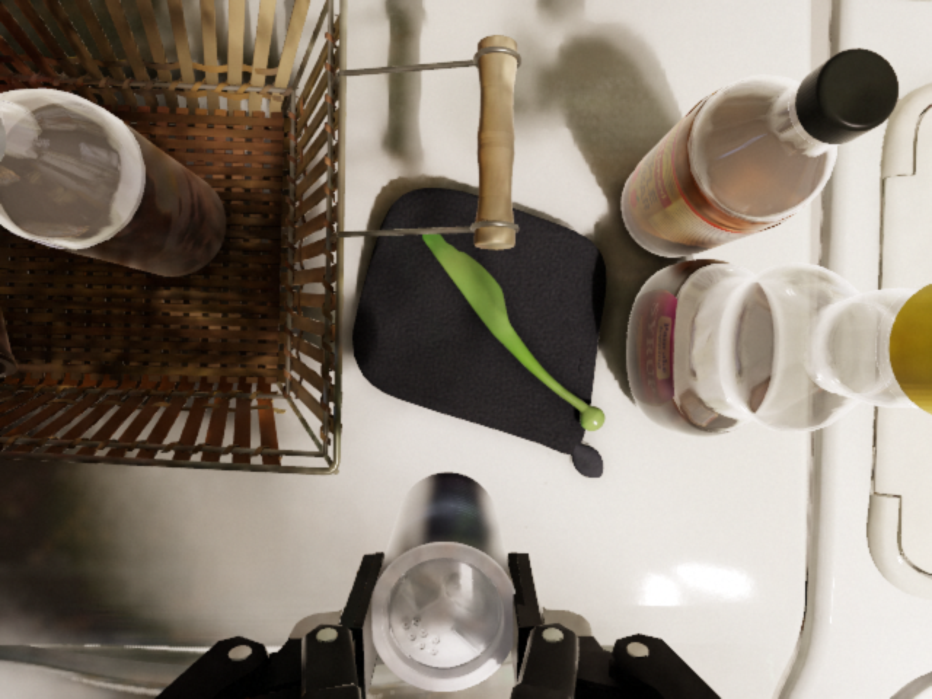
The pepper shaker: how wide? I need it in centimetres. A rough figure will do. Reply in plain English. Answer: Close to 4 centimeters.
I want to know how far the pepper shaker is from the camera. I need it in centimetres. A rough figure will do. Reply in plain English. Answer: Close to 17 centimeters.
